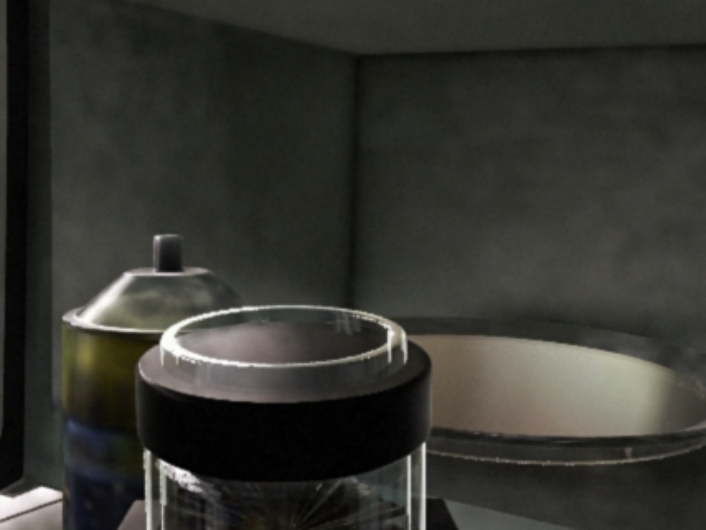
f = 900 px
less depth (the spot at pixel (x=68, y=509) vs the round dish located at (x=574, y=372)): the spot at pixel (x=68, y=509)
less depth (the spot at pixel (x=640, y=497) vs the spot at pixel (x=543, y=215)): the spot at pixel (x=640, y=497)
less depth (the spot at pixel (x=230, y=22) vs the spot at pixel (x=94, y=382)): the spot at pixel (x=94, y=382)
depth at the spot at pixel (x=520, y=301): 0.681 m
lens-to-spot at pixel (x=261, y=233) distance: 0.621 m
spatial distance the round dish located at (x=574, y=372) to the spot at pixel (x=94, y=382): 0.363 m
